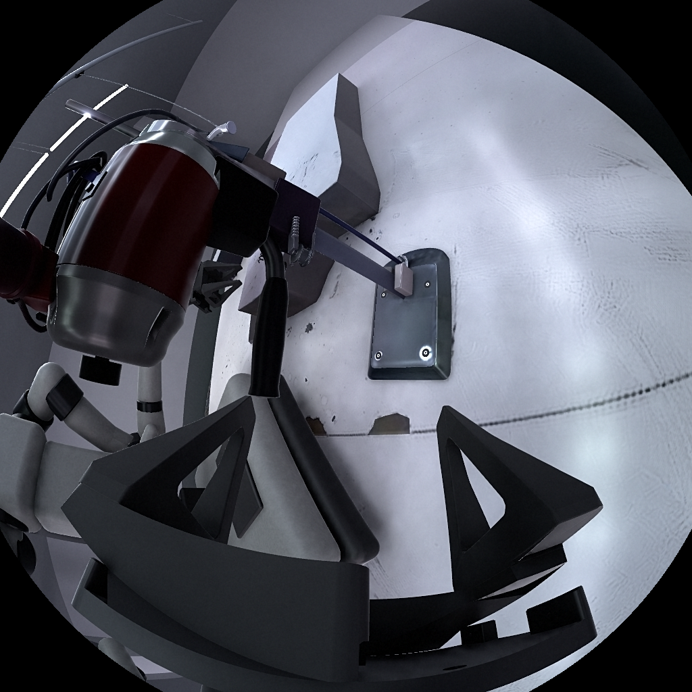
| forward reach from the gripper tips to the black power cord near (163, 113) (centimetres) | 13.9 |
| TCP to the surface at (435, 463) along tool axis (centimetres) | 16.6 |
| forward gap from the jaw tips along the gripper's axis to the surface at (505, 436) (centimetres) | 13.9 |
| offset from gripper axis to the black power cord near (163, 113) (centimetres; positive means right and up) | (-18.0, 20.7) |
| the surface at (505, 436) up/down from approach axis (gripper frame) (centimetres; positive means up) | -17.9 |
